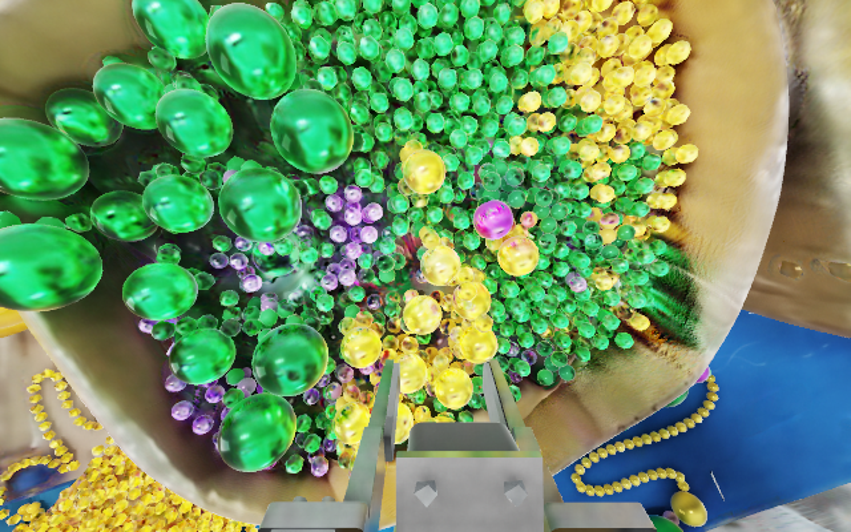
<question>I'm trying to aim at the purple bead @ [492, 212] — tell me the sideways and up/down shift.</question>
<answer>Correction is 1.6 inches to the right and 2.4 inches up.</answer>
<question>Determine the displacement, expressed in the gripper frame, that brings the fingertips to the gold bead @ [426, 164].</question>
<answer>0.3 inches to the left, 3.7 inches up and 3.4 inches forward.</answer>
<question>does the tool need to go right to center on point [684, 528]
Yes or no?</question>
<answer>Yes.</answer>
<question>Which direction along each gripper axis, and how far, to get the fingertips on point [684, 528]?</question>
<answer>The TCP reaches point [684, 528] after a tool-frame translation of 11.0 inches to the right, 11.5 inches down and 3.3 inches forward.</answer>
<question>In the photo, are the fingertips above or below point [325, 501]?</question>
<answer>The fingertips appear above point [325, 501] in the photo.</answer>
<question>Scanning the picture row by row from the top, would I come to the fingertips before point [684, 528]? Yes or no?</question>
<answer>Yes.</answer>
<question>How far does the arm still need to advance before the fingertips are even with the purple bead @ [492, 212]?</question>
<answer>Roughly 3.7 inches.</answer>
